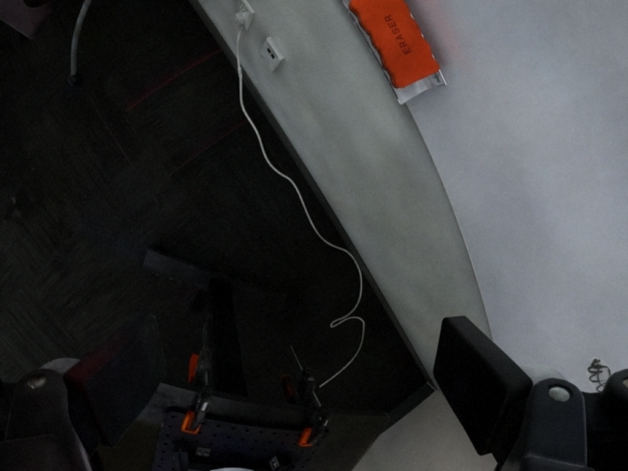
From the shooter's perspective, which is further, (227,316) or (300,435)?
(227,316)

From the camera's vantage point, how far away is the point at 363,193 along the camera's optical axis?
2.700 ft

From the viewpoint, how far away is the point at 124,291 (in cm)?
110.7

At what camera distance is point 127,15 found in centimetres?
84.8

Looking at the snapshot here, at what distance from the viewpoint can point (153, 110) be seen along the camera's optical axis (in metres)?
0.995

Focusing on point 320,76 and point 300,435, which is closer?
point 300,435

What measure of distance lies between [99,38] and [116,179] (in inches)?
23.69

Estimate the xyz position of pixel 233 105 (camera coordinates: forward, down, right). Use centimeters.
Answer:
(109.4, -50.5, -31.4)

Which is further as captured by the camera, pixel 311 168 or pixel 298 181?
pixel 298 181

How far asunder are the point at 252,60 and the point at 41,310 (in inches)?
54.41

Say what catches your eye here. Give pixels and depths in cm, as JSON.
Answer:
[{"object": "orange eraser", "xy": [411, 61], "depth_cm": 27.6}]

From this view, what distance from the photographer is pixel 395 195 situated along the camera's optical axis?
2.189ft

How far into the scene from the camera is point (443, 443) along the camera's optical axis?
1413 mm

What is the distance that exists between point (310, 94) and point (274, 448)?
765mm

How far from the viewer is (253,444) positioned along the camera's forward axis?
1.473 feet

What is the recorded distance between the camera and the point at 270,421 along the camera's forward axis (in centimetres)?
46.2

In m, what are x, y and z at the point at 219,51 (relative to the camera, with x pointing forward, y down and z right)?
(1.020, -0.726, -0.371)

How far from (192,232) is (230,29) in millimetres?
768
